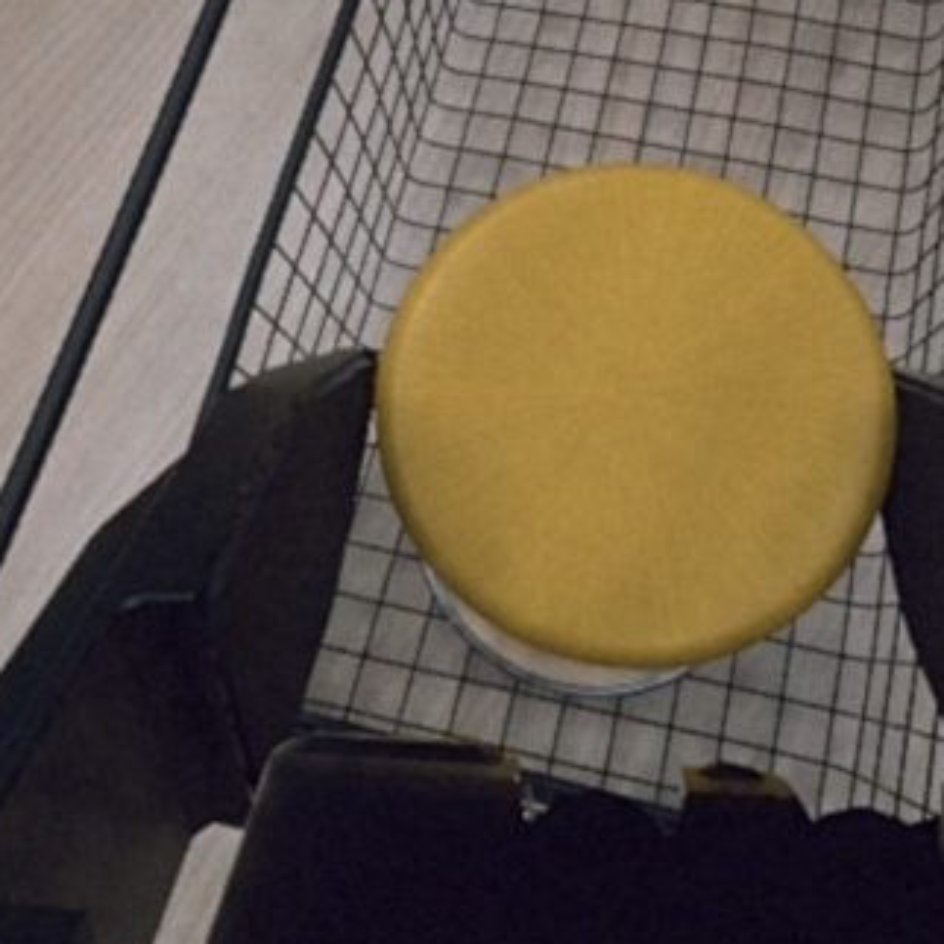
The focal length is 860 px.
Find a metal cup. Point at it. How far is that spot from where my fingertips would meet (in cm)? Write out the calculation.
Where the fingertips would meet: at (624, 372), depth ≈ 11.2 cm
Metal cup: at (581, 482), depth ≈ 9.3 cm
Ahead = object depth − fingertip depth = 9.3 − 11.2 = -1.9 cm
Right of the fingertips ≈ -0.7 cm
Down from the fingertips ≈ 1.2 cm
Total distance = √(ahead² + right² + down²) = √((-1.9)² + (-0.7)² + 1.2²) = 2.4 cm
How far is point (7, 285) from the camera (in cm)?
24.6
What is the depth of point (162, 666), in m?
0.06
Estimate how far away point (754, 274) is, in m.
0.10
